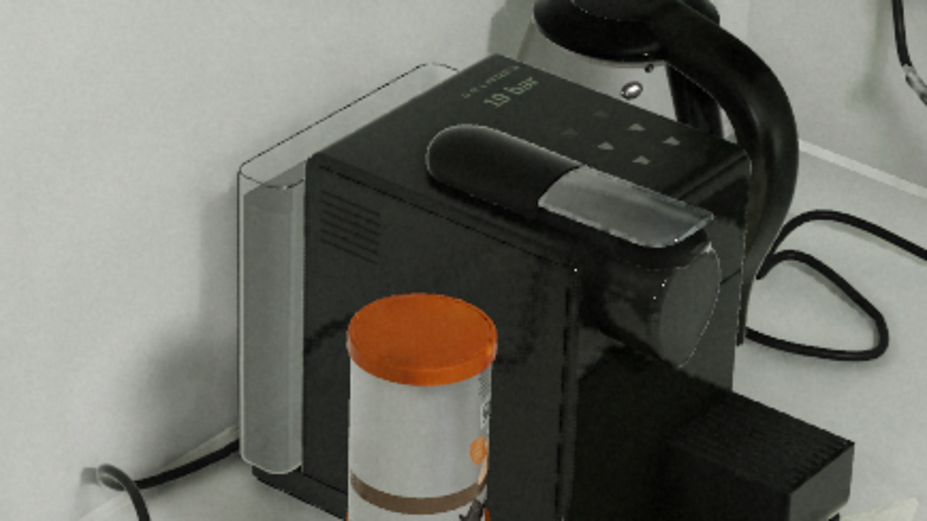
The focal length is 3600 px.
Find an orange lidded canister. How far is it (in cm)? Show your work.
Position in the image: (426, 477)
Opposite edges: (348, 455), (486, 461)
Span in the image = sqrt((486 - 348)**2 + (461 - 455)**2) = 138 px
Real span ~ 7.1 cm
Distance from the camera = focal length * real span / span in the image = 3600 * 7.1 / 138 = 185.2 cm
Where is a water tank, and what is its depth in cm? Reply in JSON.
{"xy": [268, 285], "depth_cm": 205.6}
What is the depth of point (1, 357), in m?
1.991
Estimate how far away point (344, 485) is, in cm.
211.1
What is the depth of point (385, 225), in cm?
200.1
